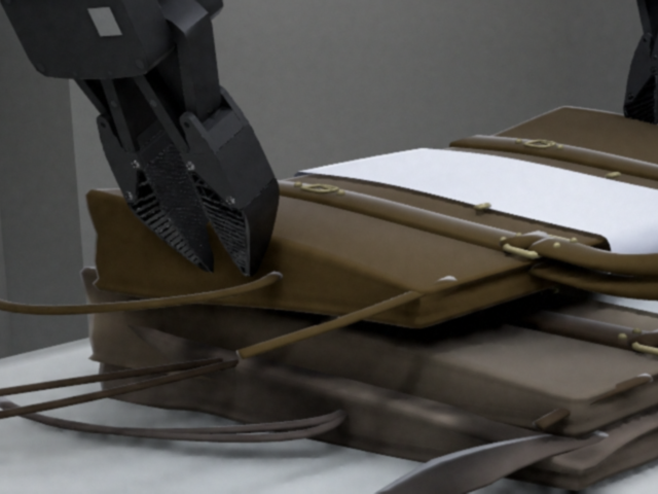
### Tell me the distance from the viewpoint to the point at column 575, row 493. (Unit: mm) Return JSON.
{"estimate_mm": 614}

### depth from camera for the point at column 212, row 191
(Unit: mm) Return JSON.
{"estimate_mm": 664}

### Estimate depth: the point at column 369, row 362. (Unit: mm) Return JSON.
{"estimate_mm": 692}

